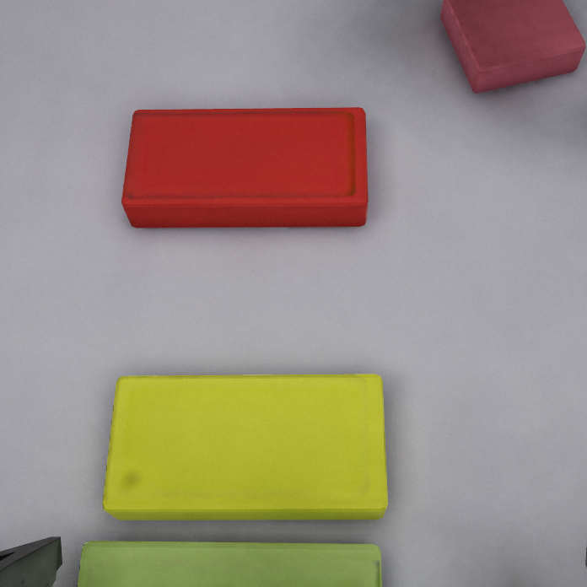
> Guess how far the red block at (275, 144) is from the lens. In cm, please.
20.1 centimetres.
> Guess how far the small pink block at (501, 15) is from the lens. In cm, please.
21.9 centimetres.
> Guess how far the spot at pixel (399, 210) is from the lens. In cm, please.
20.5 centimetres.
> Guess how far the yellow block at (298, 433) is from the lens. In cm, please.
16.7 centimetres.
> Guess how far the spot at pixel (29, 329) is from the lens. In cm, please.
19.5 centimetres.
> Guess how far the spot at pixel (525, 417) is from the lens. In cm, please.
18.0 centimetres.
